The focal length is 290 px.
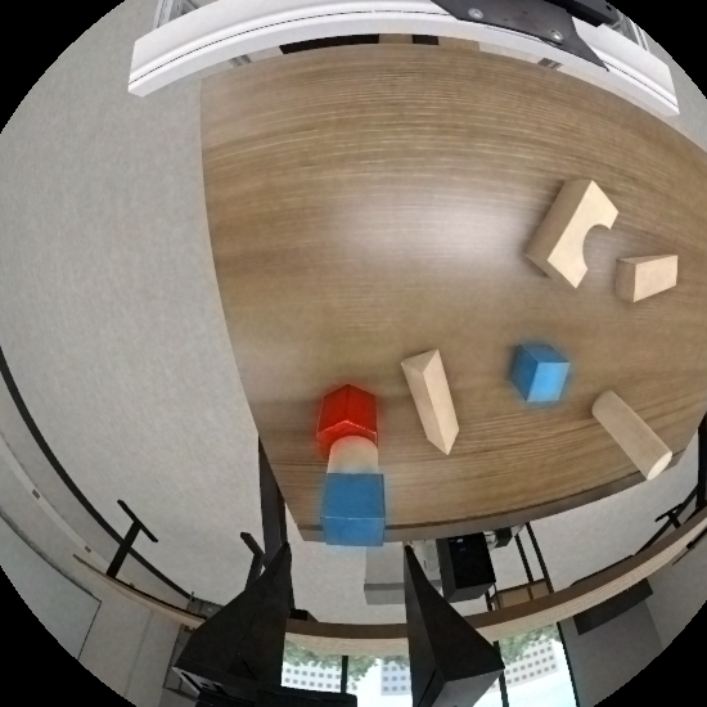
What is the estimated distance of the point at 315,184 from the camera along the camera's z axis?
0.480 feet

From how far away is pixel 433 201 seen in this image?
14.7cm

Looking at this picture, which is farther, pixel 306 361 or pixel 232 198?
pixel 306 361

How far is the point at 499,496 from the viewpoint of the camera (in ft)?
0.844

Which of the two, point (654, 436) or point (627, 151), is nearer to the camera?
point (627, 151)

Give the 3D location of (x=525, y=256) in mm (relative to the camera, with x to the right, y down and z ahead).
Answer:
(108, -61, 155)

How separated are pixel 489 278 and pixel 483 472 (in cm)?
18.0

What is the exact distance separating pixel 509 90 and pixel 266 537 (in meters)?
0.416

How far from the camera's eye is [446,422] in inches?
7.71

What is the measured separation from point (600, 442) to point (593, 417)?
53 mm

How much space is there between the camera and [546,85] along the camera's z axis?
0.099 meters

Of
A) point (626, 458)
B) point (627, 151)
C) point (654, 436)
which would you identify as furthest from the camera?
point (626, 458)

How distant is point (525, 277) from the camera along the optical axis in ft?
0.528

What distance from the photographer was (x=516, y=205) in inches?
5.57

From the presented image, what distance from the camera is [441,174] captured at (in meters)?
0.139

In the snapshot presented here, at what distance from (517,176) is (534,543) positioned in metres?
1.849

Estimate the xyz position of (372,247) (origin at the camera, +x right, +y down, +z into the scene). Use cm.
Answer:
(1.1, -6.1, 16.1)

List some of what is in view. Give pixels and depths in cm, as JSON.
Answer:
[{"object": "red hexagonal block", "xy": [343, 420], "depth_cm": 16.7}, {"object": "plain wooden triangular prism", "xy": [428, 372], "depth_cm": 17.5}, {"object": "short plain wooden cylinder", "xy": [363, 453], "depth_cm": 15.9}, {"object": "blue cube", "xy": [361, 521], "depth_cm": 11.8}, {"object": "plain wooden arch", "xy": [552, 242], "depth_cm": 12.8}, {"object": "plain wooden block", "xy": [638, 278], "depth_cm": 13.2}]
